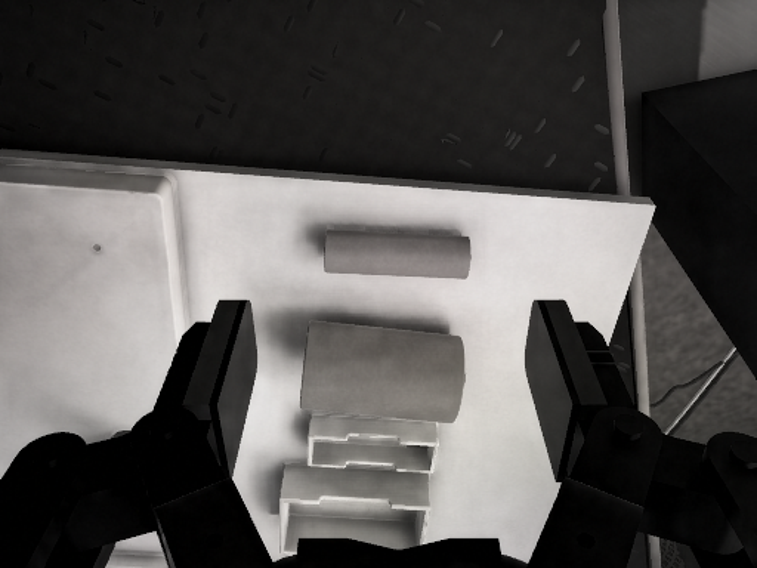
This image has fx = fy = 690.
Lateral offset, tool tip to the thick grey cylinder at pixel <348, 361>, in cm?
Left: 1.4 cm.
From this vantage point, how far off is the thin grey rod, in cm?
23.4 cm.
how far do the fingers have to go forward to get to the thick grey cylinder at pixel <348, 361>
(in cm)
5.5 cm.
Is the gripper's aim off the thin grey rod by no more than 4 cm? True or false?
True.
how much further forward from fingertips to the spot at <632, 292>
(in cm)
9.0 cm.
Estimate how much forward motion is left before the fingertips come level with the spot at <150, 139>. (in cm)
9.0 cm.
Am I, at my fingertips, closer than 7.7 cm to the spot at <55, 358>? True or false?
False.
